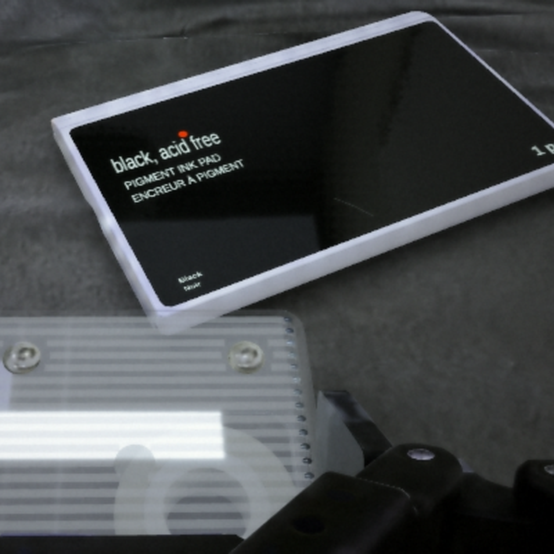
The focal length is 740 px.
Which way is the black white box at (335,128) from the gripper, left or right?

Right.

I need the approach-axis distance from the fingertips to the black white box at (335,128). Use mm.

153 mm.

